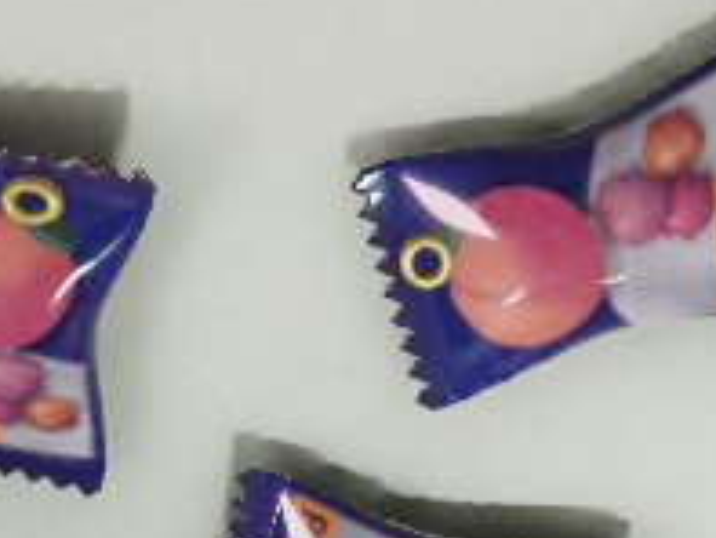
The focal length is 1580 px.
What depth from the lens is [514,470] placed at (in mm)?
225

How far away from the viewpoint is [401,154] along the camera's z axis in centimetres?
20.9

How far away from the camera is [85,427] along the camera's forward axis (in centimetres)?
20.9

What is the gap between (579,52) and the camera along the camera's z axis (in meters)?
0.21

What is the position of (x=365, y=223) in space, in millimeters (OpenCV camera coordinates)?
(1, -6, 212)

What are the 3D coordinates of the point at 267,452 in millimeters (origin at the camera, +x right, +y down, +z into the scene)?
(-13, 26, 222)

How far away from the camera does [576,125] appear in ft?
0.69

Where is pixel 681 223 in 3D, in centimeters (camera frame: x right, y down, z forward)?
(4.0, -0.6, 20.2)

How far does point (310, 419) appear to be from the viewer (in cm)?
22.1

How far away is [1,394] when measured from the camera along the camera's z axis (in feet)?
0.67

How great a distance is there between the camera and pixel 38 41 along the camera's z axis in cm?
20.1

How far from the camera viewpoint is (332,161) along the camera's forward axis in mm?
209
